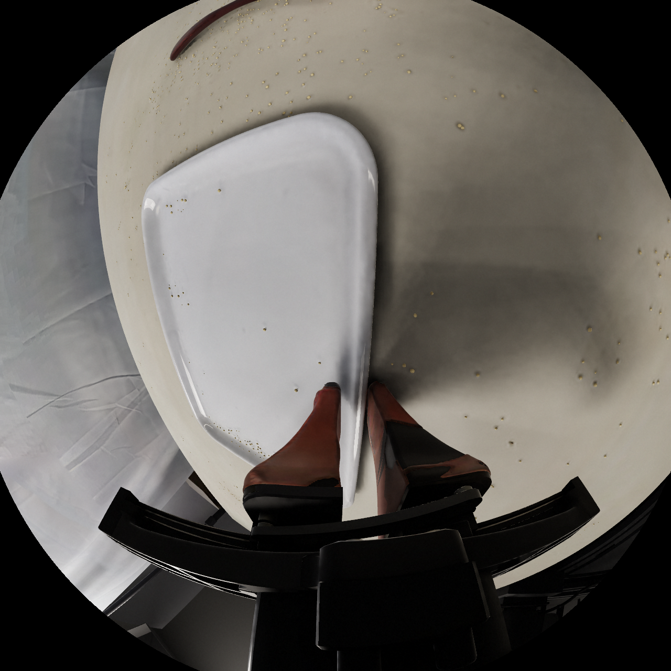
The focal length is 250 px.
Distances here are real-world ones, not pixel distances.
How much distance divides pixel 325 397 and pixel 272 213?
3.34 inches

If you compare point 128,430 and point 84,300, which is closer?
point 84,300

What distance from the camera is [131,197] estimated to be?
166mm

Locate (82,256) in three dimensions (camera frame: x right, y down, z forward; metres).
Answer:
(-0.501, -0.156, 0.293)

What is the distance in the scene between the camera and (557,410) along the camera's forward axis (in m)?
0.077

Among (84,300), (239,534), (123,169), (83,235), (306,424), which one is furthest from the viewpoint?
(84,300)

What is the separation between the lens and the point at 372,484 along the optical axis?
157 millimetres

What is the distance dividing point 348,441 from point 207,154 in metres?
0.175

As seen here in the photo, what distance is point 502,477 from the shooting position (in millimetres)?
104

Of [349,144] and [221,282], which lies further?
[221,282]

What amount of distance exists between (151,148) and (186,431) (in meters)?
0.402

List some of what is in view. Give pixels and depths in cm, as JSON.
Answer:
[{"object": "white tray", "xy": [251, 307], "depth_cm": 13.3}]

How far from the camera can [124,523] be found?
0.128 feet

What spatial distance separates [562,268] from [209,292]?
0.184 meters

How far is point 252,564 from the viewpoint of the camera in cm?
3.0

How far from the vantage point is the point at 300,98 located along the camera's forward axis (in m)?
0.073

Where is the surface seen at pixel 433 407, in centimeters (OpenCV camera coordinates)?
(4.6, 3.4, 10.8)

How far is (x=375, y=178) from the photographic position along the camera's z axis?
6.9 centimetres
